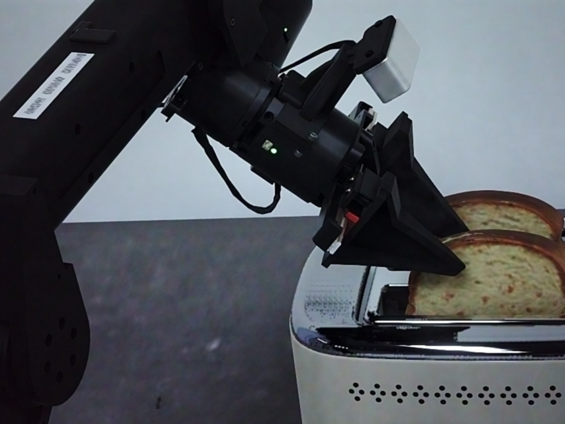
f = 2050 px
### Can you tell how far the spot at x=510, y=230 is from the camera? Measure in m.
1.25 meters

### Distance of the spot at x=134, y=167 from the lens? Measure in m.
1.75 meters

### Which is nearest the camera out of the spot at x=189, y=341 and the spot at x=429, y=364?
the spot at x=429, y=364

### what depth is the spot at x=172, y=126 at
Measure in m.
1.72 meters

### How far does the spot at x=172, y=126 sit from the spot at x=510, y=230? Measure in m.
0.53 meters

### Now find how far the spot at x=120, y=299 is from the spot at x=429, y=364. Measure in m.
0.49 meters

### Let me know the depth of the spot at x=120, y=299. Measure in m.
1.65 meters

